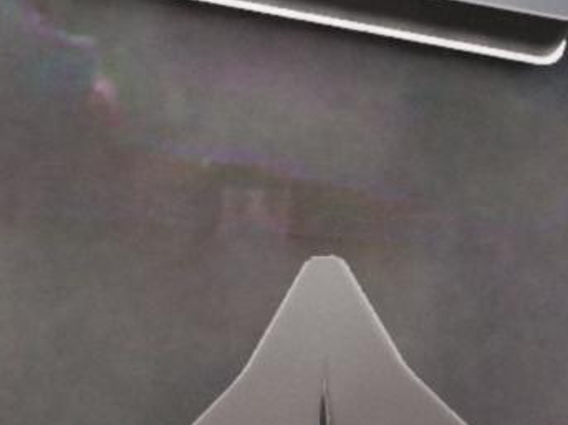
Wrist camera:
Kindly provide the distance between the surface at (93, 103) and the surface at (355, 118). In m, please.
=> Estimated: 0.07 metres.
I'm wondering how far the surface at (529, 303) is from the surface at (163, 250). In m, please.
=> About 0.09 metres, straight-line.
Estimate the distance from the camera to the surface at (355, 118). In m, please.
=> Its depth is about 0.23 metres.
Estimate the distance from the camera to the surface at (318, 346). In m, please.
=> About 0.09 metres from the camera.
